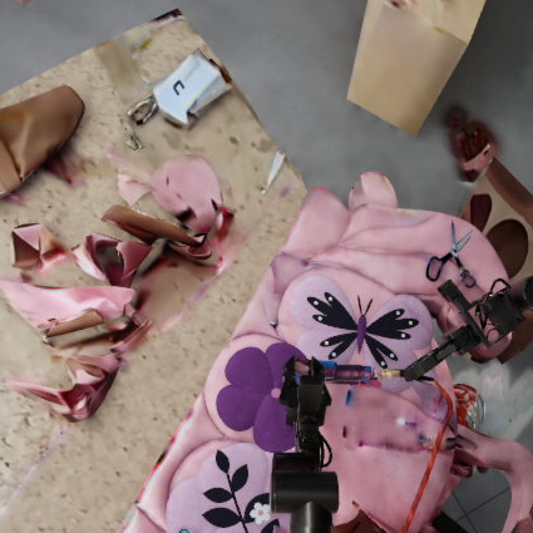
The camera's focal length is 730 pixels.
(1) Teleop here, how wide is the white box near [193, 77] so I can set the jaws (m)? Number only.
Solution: 0.13
